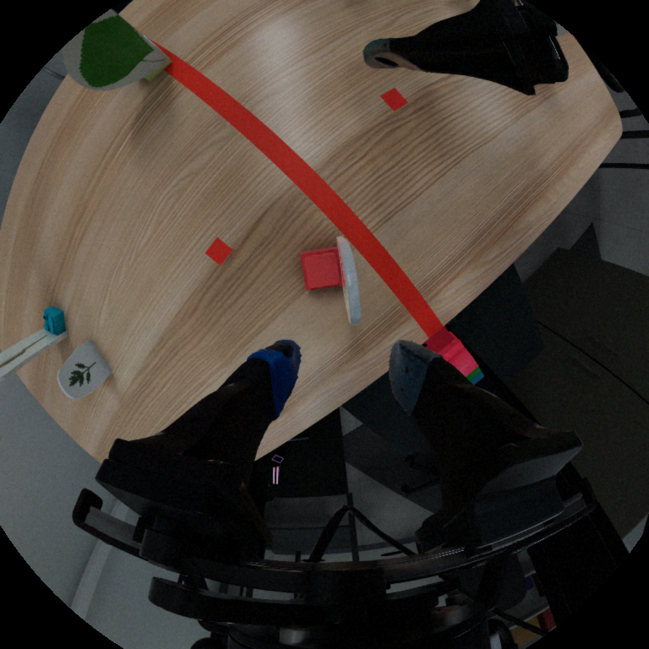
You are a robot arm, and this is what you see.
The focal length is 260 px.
[INFO] lens-to-spot at (113, 158) distance: 0.175 metres
[INFO] range to the spot at (321, 464): 1.241 metres
[INFO] sensor-to-spot at (504, 95) distance: 0.157 metres
[INFO] depth of the spot at (292, 285): 0.238 metres
